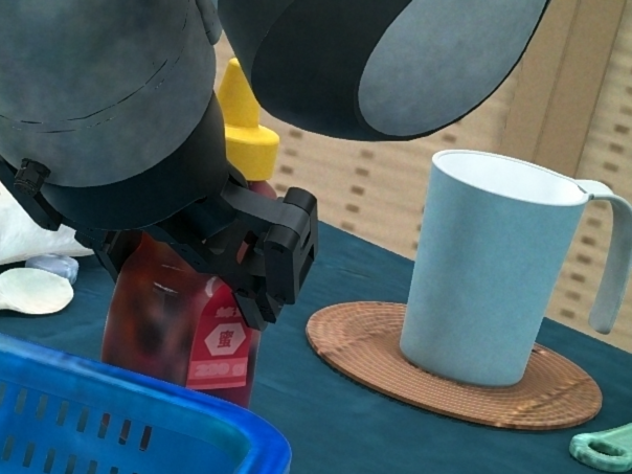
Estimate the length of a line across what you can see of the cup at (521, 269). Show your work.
Physical size ~ 11.8 cm
Edges: (501, 386), (540, 166)
Size in pixels = sqrt((540 - 501)**2 + (386 - 166)**2) = 223 px
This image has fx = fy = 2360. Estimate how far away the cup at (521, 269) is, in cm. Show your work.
Distance from the camera = focal length * physical size / size in pixels = 2360 * 11.8 / 223 = 124.9 cm
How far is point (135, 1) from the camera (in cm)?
75.9
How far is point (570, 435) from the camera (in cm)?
115.8
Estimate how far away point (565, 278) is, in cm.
174.8
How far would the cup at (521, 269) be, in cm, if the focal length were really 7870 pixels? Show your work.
Distance from the camera = focal length * physical size / size in pixels = 7870 * 11.8 / 223 = 416.4 cm
